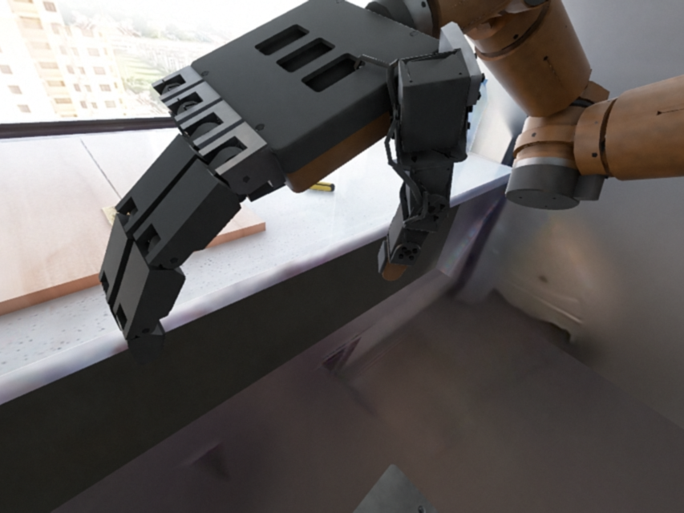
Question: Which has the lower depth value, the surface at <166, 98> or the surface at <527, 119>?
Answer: The surface at <166, 98>.

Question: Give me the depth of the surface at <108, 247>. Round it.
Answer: 0.19 m.

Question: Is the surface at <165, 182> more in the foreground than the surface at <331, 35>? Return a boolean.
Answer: True

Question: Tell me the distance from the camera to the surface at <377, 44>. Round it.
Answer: 0.18 m.

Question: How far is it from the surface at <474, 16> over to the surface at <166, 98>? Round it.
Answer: 0.22 m.

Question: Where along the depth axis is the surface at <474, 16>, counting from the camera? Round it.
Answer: 0.21 m.

